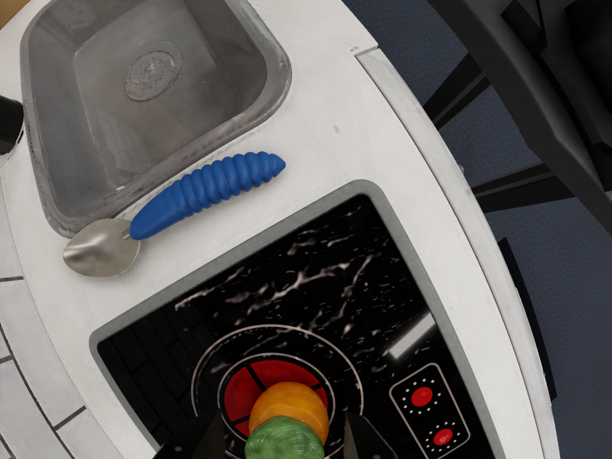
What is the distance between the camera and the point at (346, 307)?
About 6.0 inches.
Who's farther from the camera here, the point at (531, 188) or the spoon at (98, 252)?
The more distant is the point at (531, 188).
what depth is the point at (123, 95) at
Depth: 8.5 inches.
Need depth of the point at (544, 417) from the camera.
Maybe 6.0 inches.
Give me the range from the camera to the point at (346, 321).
The camera is 6.0 inches from the point at (346, 321).
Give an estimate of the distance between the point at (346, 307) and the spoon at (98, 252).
approx 5.7 inches
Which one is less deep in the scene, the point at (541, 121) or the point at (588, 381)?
Should be the point at (541, 121).
